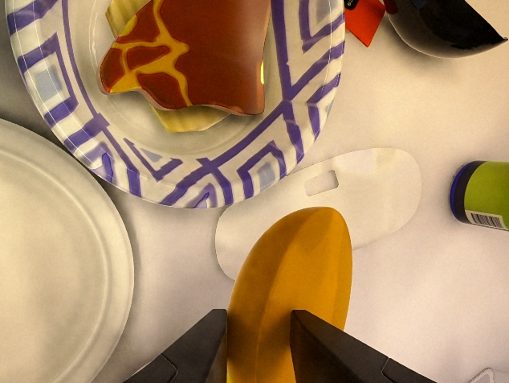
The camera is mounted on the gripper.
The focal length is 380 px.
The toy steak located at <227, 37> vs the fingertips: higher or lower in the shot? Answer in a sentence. In the shot, the toy steak located at <227, 37> appears higher than the fingertips.
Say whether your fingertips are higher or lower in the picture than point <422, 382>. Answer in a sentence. In the picture, the fingertips appear higher than point <422, 382>.
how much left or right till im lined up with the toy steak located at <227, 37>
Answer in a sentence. The arm's lateral step to align the jaws with the toy steak located at <227, 37> is 7 mm to the left.
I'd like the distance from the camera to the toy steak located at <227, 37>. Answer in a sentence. The camera depth at the toy steak located at <227, 37> is 177 mm.
